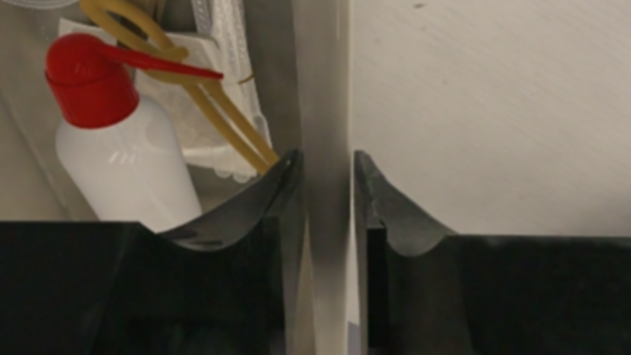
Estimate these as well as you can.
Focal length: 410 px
depth of the clear plastic labware at (219,6)
A. 13.3 cm
B. 21.5 cm
B
With the spot at (522,97) as zero, what's the depth of the spot at (506,184)?
A. 3.0 cm
B. 2.0 cm
C. 6.9 cm
D. 4.6 cm
D
Kindly provide the distance between the spot at (265,114) and the clear plastic labware at (219,6).
A. 15.3 cm
B. 7.8 cm
C. 4.0 cm
B
From the camera's point of view, which is nearer: the spot at (415,54) or the spot at (580,212)?
A. the spot at (580,212)
B. the spot at (415,54)
B
Let me know whether the spot at (47,95) is farther from the camera than 50 cm.
A. No
B. Yes
A
distance camera the spot at (265,114)
A. 46.3 cm
B. 27.3 cm
B
Depth estimate for the spot at (454,195), please.
A. 6.8 cm
B. 14.4 cm
C. 30.6 cm
D. 65.0 cm
C
